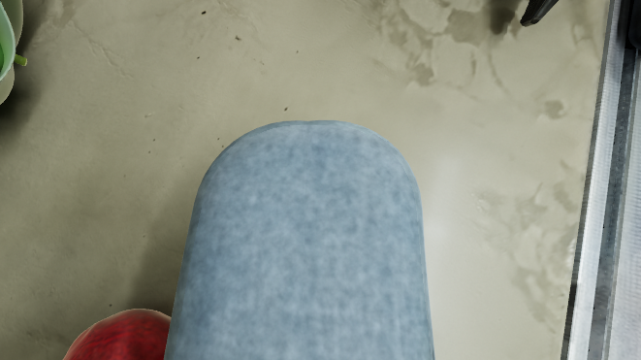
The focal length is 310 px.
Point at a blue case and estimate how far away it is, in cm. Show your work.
Pixel: (327, 278)
Endpoints: (166, 343), (433, 343)
Size in the image = 433 - 166 = 267 px
Real size ~ 5.7 cm
Distance = focal length * real size / size in the image = 310 * 5.7 / 267 = 6.6 cm
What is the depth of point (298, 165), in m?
0.079
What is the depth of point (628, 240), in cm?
17.7
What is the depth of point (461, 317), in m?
0.168
